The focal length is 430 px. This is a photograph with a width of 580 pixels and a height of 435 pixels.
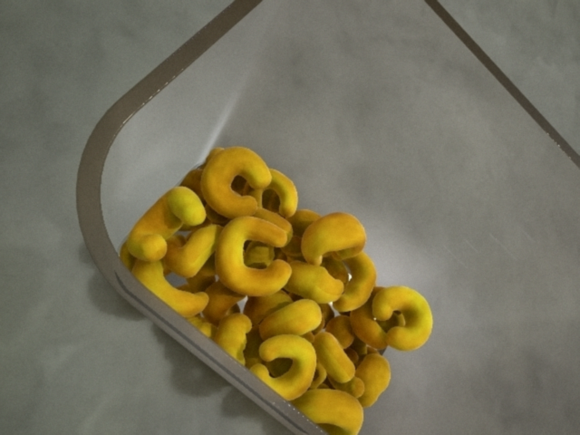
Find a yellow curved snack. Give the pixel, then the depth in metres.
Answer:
[325, 238], 0.187 metres

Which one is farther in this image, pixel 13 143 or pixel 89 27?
pixel 89 27

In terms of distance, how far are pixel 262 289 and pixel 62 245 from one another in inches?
3.89

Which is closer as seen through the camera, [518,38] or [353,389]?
[353,389]

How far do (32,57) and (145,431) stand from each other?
19.1 cm

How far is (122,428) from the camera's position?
0.643ft

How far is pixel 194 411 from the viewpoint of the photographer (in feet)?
0.685

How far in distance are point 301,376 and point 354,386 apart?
3.0 centimetres

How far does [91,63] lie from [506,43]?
12.56 inches

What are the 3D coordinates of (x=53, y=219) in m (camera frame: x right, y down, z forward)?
(-0.113, 0.001, 0.202)

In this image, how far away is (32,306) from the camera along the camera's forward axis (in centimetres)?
19.2

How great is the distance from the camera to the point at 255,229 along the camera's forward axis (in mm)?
184

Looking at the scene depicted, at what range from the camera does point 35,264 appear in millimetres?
196

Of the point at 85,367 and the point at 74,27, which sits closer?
the point at 85,367

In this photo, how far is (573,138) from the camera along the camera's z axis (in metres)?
0.363

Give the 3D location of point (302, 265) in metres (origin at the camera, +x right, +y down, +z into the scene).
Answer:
(0.006, 0.022, 0.201)

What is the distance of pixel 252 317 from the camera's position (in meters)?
0.198

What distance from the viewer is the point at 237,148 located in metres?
0.194
